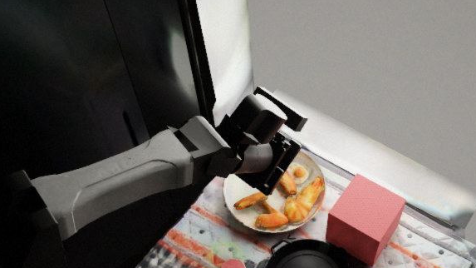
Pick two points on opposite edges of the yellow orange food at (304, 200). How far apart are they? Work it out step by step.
Real size ≈ 8.4 cm
Edges: (285, 215), (320, 190)
Size in pixels = √((320 − 285)² + (215 − 190)²) = 43 px
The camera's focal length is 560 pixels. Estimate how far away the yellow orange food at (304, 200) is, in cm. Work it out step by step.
Distance from the camera = focal length × real size ÷ size in pixels = 560 × 8.4 ÷ 43 = 109.4 cm
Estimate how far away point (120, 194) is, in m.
0.68
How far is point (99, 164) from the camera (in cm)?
68.1
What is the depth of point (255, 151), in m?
0.84
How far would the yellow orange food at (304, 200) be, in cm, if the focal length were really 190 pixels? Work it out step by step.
Distance from the camera = focal length × real size ÷ size in pixels = 190 × 8.4 ÷ 43 = 37.1 cm
